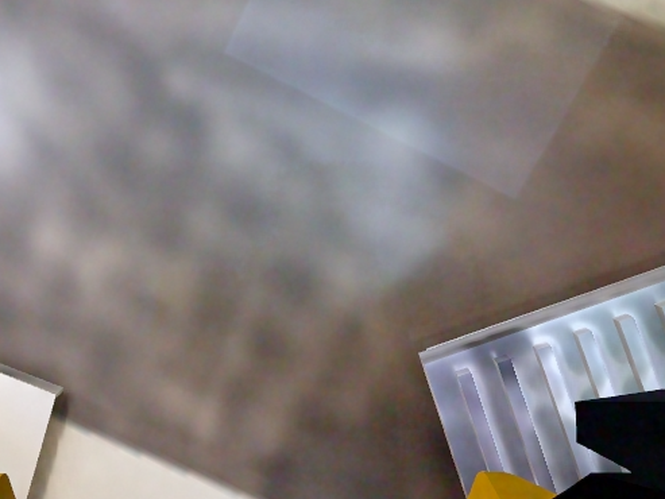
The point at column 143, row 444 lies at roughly 20.1 cm from the camera.
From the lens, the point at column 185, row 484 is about 20.3 cm away.
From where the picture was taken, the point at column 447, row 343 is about 19.2 cm away.
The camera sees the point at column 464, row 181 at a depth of 19.4 cm.
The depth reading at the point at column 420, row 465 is 20.4 cm.
